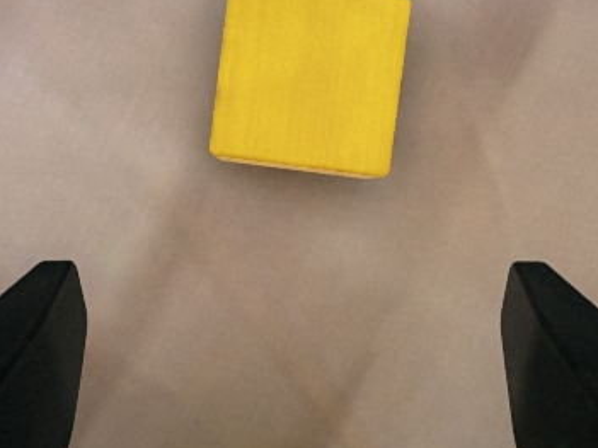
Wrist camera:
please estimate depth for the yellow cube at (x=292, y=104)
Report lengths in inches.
roughly 5.7 inches

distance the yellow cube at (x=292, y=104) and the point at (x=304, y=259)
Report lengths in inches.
roughly 1.6 inches

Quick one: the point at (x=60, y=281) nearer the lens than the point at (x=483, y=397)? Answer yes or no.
yes

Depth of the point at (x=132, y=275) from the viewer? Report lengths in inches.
roughly 6.9 inches

